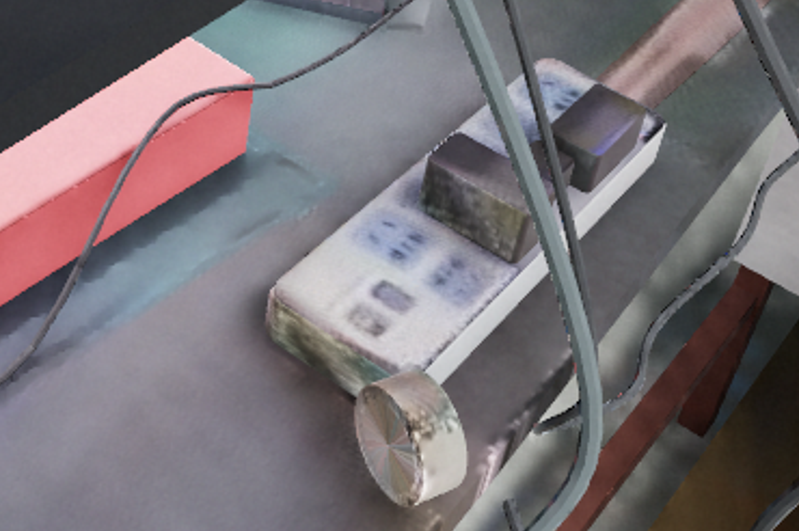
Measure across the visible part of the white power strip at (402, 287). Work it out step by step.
Real size ≈ 9.5 cm
Opposite edges: (346, 222), (464, 359)
Size in the image = sqrt((464 - 346)^2 + (359 - 222)^2) = 181 px
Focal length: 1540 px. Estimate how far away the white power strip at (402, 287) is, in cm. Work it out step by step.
Distance from the camera = focal length * real size / size in the image = 1540 * 9.5 / 181 = 80.8 cm
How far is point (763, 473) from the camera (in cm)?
160.5
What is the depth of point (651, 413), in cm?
148.8
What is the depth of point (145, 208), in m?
0.84
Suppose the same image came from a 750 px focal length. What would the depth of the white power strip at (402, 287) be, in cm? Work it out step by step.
Distance from the camera = focal length * real size / size in the image = 750 * 9.5 / 181 = 39.4 cm
